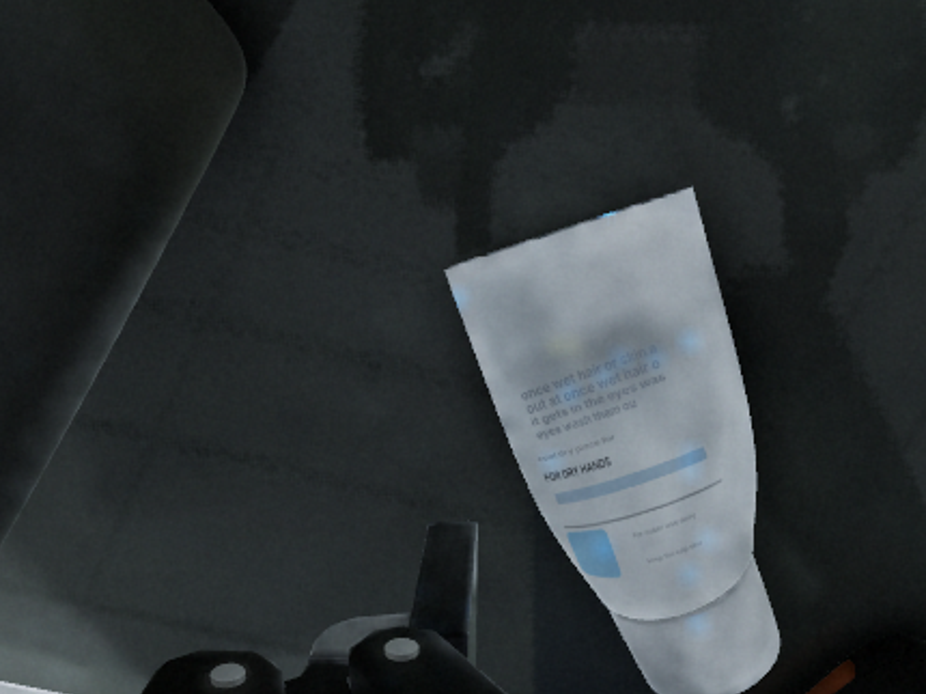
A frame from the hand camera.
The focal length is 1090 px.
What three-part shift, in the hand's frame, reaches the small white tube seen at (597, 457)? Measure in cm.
left 1.3 centimetres, up 0.9 centimetres, forward 2.5 centimetres
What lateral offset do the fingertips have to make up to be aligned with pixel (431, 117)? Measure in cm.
left 4.2 centimetres
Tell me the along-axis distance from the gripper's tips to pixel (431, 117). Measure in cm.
2.4 centimetres
